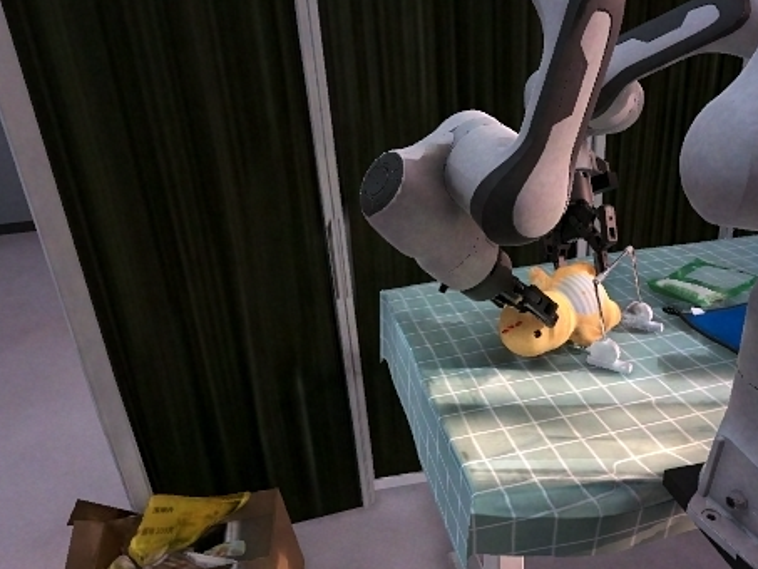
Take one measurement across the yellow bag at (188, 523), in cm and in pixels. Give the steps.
Physical size ≈ 10.9 cm
Edge pixels: (175, 495), (196, 540)
Size in the image = sqrt((196 - 175)^2 + (540 - 495)^2) = 50 px
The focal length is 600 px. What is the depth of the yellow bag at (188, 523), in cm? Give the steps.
Distance = focal length * physical size / size in the image = 600 * 10.9 / 50 = 130.8 cm
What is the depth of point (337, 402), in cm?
147.8
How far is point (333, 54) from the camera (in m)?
1.196
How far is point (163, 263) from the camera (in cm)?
122.8
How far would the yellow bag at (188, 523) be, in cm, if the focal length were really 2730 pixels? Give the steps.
Distance = focal length * physical size / size in the image = 2730 * 10.9 / 50 = 595.1 cm
